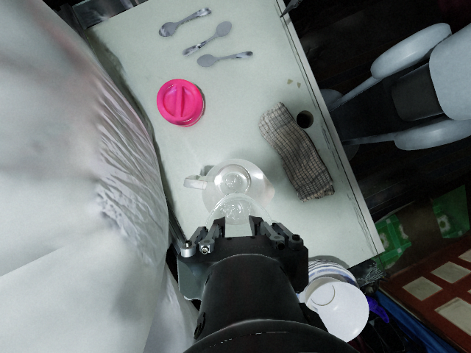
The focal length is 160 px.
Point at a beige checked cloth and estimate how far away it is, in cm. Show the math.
Position in the image: (296, 143)
Edges: (269, 108), (322, 197)
Apparent span = √((322 - 269)² + (197 - 108)²) = 104 px
Real span ≈ 35.3 cm
Distance = focal length × real span / apparent span = 160 × 35.3 / 104 = 54.3 cm
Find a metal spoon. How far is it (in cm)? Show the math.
Position in the image: (167, 29)
Edges: (159, 34), (207, 7)
Apparent span = √((207 - 159)² + (34 - 7)²) = 55 px
Real span ≈ 17.4 cm
Distance = focal length × real span / apparent span = 160 × 17.4 / 55 = 50.6 cm
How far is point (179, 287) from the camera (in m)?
0.109
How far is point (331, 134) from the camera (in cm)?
55.0
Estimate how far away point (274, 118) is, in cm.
53.3
